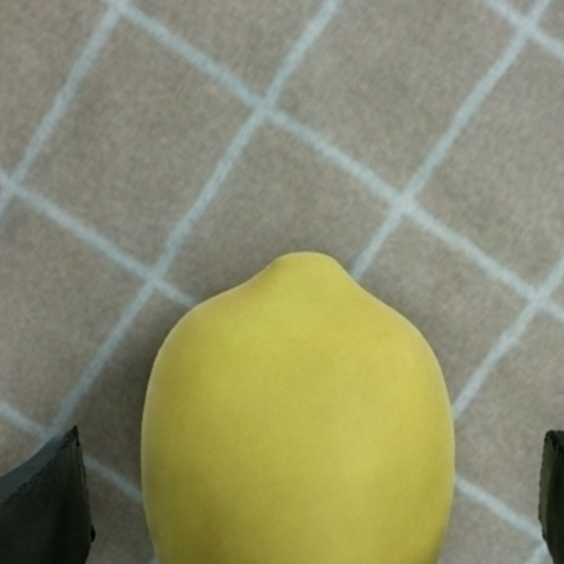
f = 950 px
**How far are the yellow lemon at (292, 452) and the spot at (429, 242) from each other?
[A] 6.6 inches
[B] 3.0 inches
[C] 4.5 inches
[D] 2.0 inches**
B

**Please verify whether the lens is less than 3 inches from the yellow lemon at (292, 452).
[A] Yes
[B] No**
B

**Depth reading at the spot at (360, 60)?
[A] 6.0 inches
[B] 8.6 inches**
B

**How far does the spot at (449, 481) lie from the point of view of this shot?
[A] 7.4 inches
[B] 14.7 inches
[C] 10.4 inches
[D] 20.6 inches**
A

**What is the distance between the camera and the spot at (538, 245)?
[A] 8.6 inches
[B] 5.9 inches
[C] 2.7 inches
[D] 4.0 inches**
A

